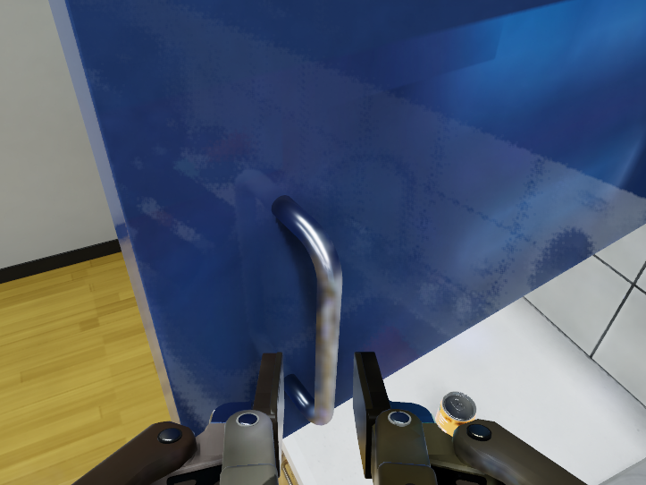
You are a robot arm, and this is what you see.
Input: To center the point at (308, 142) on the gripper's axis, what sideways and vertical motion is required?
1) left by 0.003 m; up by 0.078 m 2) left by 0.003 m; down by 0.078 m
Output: 1
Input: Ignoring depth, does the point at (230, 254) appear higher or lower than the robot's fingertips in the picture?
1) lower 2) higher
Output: 2
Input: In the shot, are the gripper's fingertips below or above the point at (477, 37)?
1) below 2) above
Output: 1
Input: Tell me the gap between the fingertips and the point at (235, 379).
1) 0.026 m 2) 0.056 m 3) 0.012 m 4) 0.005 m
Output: 2
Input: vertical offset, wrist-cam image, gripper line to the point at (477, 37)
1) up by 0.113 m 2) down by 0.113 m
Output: 1
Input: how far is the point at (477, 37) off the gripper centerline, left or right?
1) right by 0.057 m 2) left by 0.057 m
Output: 1
